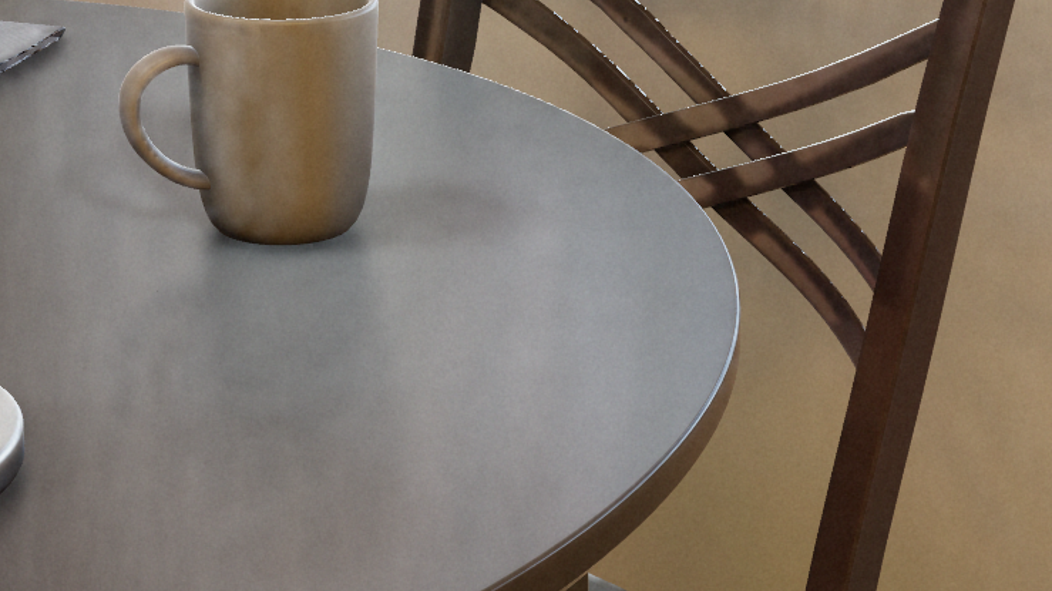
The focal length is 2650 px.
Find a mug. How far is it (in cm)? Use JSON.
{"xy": [274, 47], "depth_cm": 116.5}
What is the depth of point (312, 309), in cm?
113.0
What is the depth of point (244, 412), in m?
1.02
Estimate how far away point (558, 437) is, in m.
1.00
